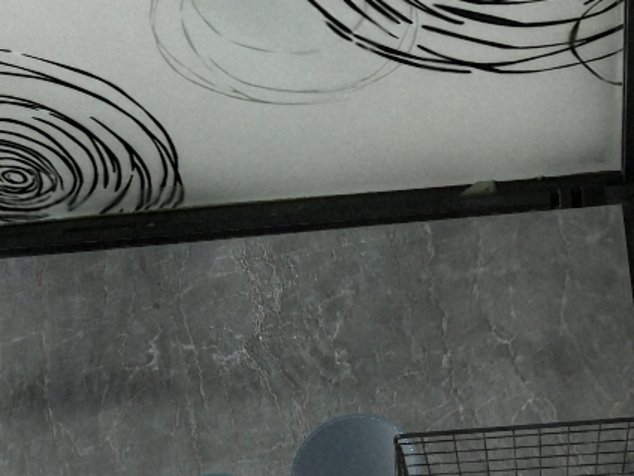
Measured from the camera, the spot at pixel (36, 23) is 101.4 cm away.
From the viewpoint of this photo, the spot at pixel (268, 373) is 104.6 cm away.
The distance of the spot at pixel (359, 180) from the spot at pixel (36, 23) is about 31.6 cm.
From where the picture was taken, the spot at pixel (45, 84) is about 107.5 cm away.
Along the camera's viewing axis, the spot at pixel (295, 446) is 100.8 cm out.
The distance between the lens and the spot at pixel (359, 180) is 116.8 cm.
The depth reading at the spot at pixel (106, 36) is 102.6 cm.
